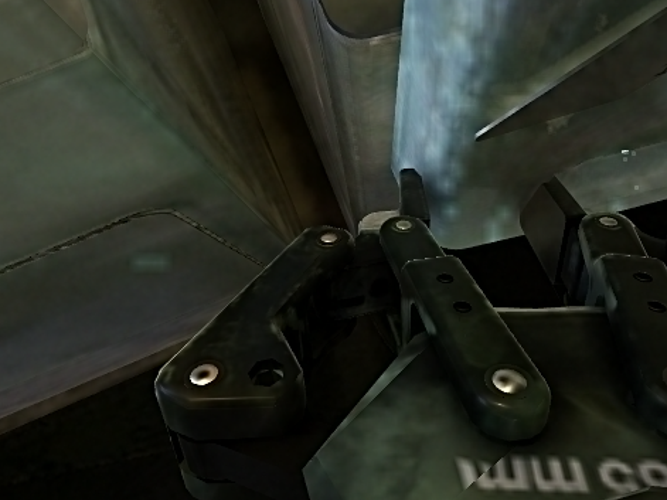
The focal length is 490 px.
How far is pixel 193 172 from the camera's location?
32.0cm

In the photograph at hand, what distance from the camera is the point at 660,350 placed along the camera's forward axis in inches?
2.93

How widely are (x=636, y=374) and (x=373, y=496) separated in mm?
43

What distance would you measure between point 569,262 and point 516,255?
0.973 meters

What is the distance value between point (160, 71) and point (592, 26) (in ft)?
0.895

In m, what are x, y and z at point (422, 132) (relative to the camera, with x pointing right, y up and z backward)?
(0.024, 0.031, -0.128)

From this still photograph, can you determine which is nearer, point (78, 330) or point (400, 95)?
point (400, 95)

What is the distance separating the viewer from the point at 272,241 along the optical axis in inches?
22.00

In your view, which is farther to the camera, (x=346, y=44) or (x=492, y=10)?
(x=346, y=44)

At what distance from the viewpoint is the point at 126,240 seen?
1.242 ft

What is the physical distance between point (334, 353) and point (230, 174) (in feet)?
2.336

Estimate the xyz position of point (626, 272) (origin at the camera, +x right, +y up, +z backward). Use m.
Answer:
(0.056, -0.004, -0.092)

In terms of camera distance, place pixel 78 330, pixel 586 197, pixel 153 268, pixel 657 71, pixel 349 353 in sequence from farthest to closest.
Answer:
pixel 349 353 → pixel 78 330 → pixel 153 268 → pixel 586 197 → pixel 657 71

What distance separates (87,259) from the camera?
1.266ft

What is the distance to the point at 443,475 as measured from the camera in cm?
6.6

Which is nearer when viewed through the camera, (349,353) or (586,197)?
(586,197)

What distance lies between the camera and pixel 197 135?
325 millimetres

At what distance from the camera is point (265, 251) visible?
0.589 meters

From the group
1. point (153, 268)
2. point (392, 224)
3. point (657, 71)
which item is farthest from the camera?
point (153, 268)

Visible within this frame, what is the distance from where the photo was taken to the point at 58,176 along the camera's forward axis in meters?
0.265

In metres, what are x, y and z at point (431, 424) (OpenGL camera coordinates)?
(0.015, -0.026, -0.074)

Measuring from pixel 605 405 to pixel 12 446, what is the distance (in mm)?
1276

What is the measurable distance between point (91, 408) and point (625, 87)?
1.180 metres
